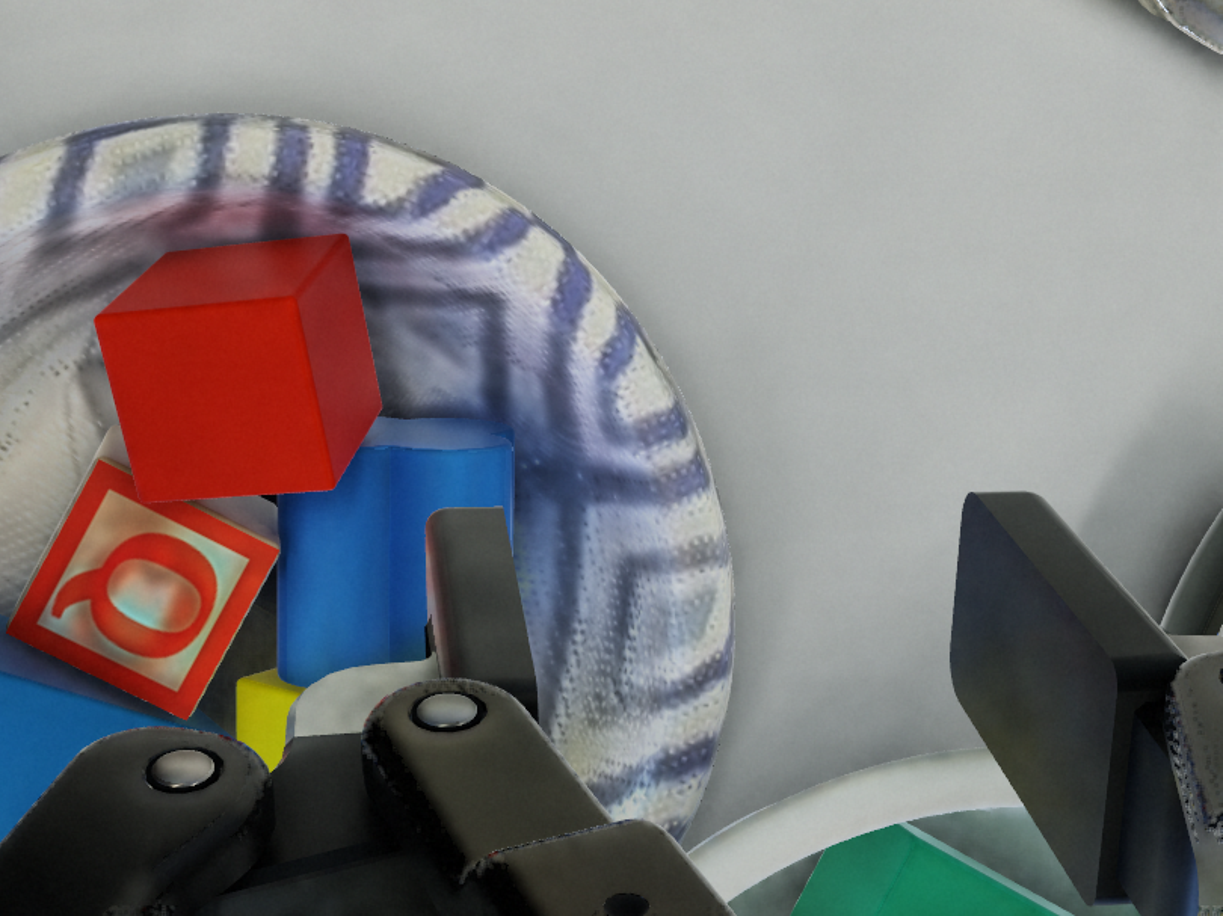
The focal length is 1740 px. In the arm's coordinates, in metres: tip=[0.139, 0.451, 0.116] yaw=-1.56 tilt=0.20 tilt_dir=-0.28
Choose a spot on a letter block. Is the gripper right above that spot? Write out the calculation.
Letter block: pixel (132, 596)
Spot straight below the gripper: (567, 415)
Offset right in the picture ≈ -0.066 m
Offset up in the picture ≈ -0.023 m
Picture right, in the arm's axes = (cos(yaw), sin(yaw)) = (cos(-1.56), sin(-1.56)) = (0.011, -1.000)
Picture up, in the arm's axes = (-sin(yaw), cos(yaw)) = (1.000, 0.011)
Move = offset right × picture right + offset up × picture up = -0.066 × (0.011, -1.000) + (-0.023) × (1.000, 0.011) = (-0.024, 0.066) m
Goal = tip + move = (0.139, 0.451) + (-0.024, 0.066) = (0.115, 0.517) m
Distance to move = √((-0.024)² + 0.066²) = 0.070 m
Lined up (within 0.02 m)? 0.070 ≥ 0.02, so no
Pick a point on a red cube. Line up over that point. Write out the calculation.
Red cube: pixel (231, 402)
Spot straight below the gripper: (567, 415)
Offset right in the picture ≈ -0.050 m
Offset up in the picture ≈ 0.008 m
Picture right, in the arm's axes = (cos(yaw), sin(yaw)) = (cos(-1.56), sin(-1.56)) = (0.011, -1.000)
Picture up, in the arm's axes = (-sin(yaw), cos(yaw)) = (1.000, 0.011)
Move = offset right × picture right + offset up × picture up = -0.050 × (0.011, -1.000) + 0.008 × (1.000, 0.011) = (0.007, 0.050) m
Goal = tip + move = (0.139, 0.451) + (0.007, 0.050) = (0.146, 0.501) m
Distance to move = √(0.007² + 0.050²) = 0.050 m
Already lined up (within 0.02 m)? 0.050 ≥ 0.02, so no
